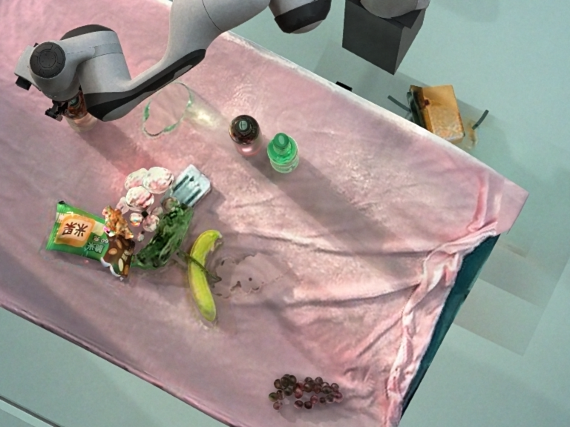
From the lens, the yellow banana at pixel (196,279) is about 431 cm away.
Measured from the camera, the brown bottle at pixel (249,139) is 423 cm away.
From where the picture was taken, the green snack bag at pixel (96,245) is about 433 cm away.
The flower bouquet at pixel (171,234) has a depth from the camera of 432 cm.
The camera sees the green soda bottle at pixel (280,160) at a depth of 424 cm.
A straight line from the green soda bottle at pixel (280,160) to the green snack bag at pixel (96,245) would be 43 cm long.
As far as I can tell, the spot at (92,108) is 389 cm from the camera.
